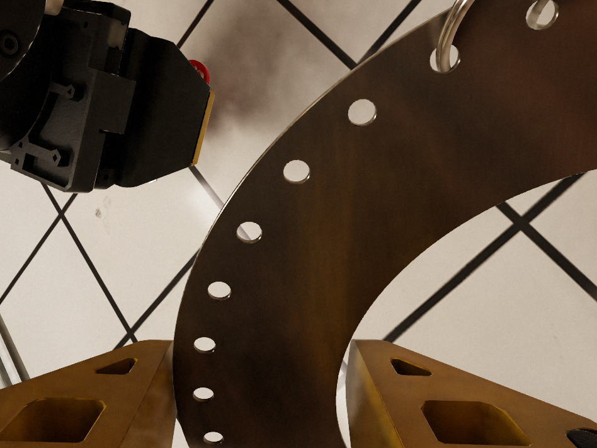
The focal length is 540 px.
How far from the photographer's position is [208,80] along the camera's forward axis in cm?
26.8

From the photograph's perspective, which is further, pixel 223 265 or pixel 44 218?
pixel 44 218

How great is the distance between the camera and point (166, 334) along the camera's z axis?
308mm

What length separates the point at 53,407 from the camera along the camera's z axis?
0.235 ft

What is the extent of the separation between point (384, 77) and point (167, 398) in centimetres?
6.0

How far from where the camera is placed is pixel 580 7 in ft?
0.21

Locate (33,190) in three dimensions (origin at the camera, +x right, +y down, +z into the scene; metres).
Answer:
(-0.188, -0.024, 0.372)

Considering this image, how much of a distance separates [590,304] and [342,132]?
0.583ft

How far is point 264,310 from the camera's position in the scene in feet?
0.27

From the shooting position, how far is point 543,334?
217mm

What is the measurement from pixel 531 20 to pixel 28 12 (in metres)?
0.09

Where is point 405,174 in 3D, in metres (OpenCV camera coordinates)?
(0.014, -0.007, 0.073)

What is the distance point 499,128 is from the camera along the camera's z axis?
0.230 feet

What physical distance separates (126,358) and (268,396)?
25 millimetres

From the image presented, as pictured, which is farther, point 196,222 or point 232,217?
point 196,222

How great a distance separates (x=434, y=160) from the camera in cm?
7.2

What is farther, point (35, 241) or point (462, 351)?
point (35, 241)
